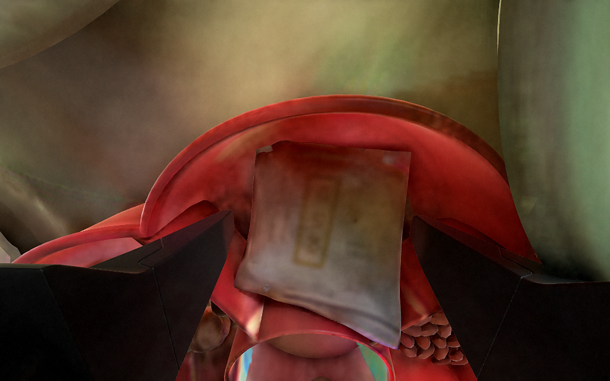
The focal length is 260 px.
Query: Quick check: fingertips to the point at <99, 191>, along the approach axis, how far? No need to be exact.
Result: Around 3 centimeters.
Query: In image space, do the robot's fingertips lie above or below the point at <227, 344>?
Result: Above.
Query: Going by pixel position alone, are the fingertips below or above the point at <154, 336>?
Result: Above.
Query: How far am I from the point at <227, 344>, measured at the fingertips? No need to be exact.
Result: Around 12 centimeters.
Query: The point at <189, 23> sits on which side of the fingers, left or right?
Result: Left.
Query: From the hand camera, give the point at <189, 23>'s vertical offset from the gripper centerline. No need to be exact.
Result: Up 8 centimeters.
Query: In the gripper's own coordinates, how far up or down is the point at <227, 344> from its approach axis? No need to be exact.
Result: Down 10 centimeters.
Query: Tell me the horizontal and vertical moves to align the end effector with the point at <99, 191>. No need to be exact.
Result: Left 12 centimeters, then up 0 centimeters.
